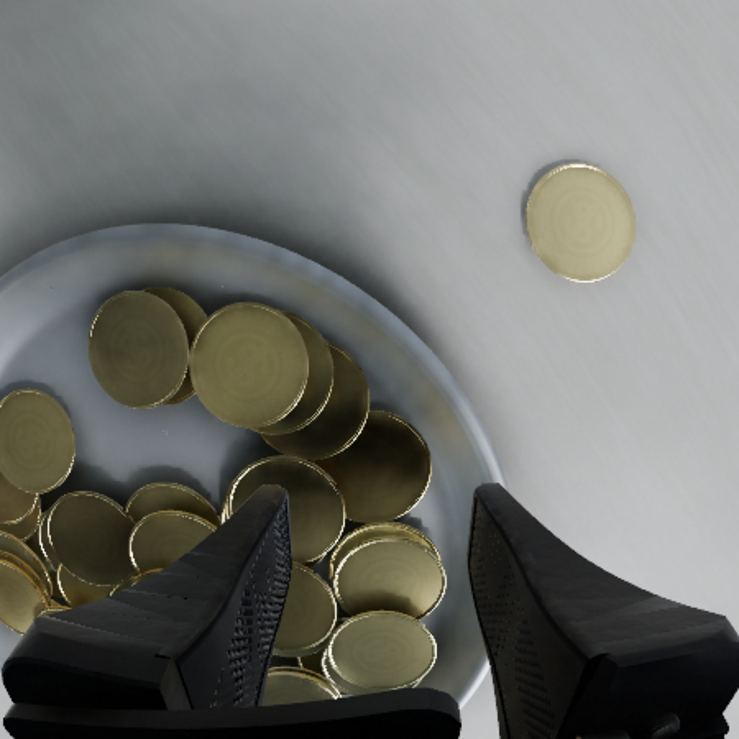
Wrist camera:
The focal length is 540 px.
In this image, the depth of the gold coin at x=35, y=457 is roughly 14.9 centimetres.
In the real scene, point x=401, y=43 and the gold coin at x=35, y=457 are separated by 16.7 centimetres, point to point.
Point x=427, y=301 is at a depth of 14.6 centimetres.
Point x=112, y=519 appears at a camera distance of 15.0 centimetres.
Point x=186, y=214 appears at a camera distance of 14.3 centimetres.
